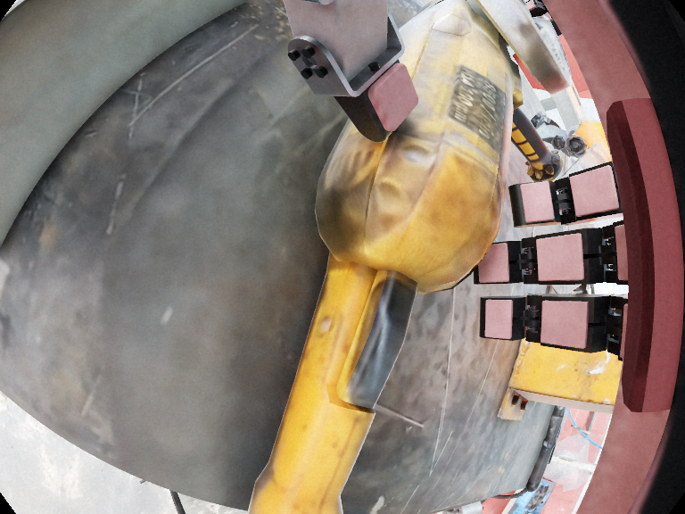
Please tell me the depth of the yellow angle grinder at (428,167) as seen from the camera.
[A] 7.5 inches
[B] 2.4 inches
[C] 4.2 inches
C
How far away does pixel (80,160) sit from the point where this was shot?
[A] 0.6 inches
[B] 4.0 inches
[C] 1.2 inches
[D] 2.2 inches
B
Which is nearest the camera out of pixel (512,344) and pixel (188,167)?
[A] pixel (512,344)
[B] pixel (188,167)
B
Tell me how far into the scene pixel (491,178) sits, measured from the camera.
[A] 4.4 inches
[B] 2.3 inches
A
is pixel (327,301) closer than 4.3 inches to the camera
[A] No
[B] Yes
A
